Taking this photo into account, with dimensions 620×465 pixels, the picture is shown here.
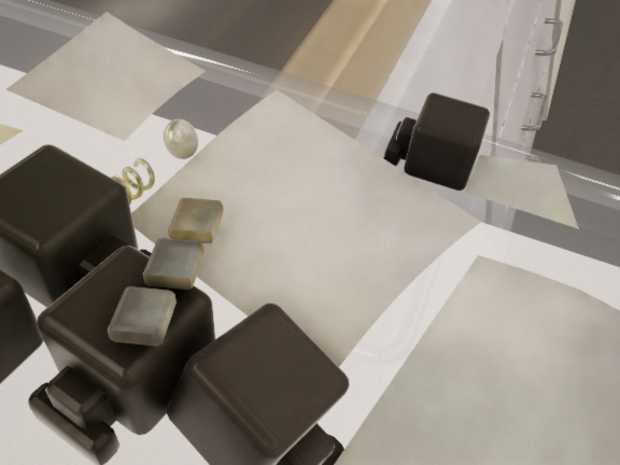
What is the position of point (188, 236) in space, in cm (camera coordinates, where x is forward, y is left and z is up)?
(11.1, 2.1, -0.1)

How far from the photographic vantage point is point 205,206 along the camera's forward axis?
11.5 centimetres

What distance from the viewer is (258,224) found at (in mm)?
142

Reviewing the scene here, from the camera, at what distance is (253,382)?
0.323ft

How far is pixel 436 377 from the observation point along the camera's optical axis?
0.390 feet

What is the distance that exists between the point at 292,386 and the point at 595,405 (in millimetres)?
59

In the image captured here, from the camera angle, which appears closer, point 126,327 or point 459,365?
point 126,327

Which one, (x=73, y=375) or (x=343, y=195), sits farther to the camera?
(x=343, y=195)

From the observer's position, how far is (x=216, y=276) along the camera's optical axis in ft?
0.428

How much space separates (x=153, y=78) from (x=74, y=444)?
100 millimetres

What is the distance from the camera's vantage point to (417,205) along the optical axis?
5.86 inches

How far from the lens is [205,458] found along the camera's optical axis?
10.7 cm

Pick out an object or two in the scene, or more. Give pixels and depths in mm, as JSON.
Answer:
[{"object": "small sheet", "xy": [87, 79], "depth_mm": 169}, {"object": "shiny bead", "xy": [184, 148], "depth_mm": 150}]

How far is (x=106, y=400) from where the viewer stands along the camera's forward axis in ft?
0.341

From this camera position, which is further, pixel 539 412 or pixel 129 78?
pixel 129 78

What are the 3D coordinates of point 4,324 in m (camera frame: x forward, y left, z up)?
(0.108, 0.050, -0.015)
